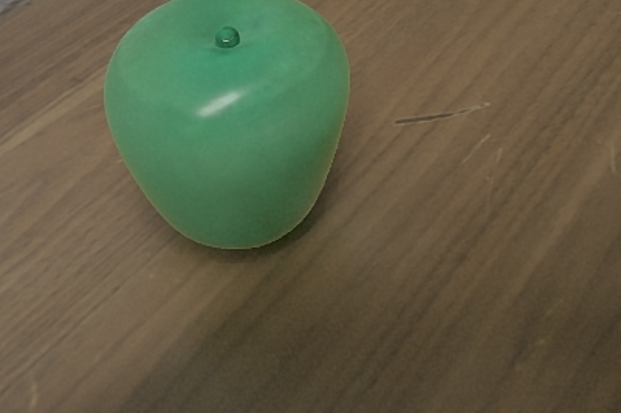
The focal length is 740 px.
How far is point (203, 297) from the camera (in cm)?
22.4
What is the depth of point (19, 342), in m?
0.215
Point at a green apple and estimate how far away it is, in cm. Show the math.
Position in the image: (253, 144)
Opposite edges: (105, 73), (335, 150)
Apparent size = √((335 - 105)² + (150 - 73)²) = 243 px
Actual size ≈ 6.6 cm
Depth = focal length × actual size / apparent size = 740 × 6.6 / 243 = 20.1 cm
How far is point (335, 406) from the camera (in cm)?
19.9
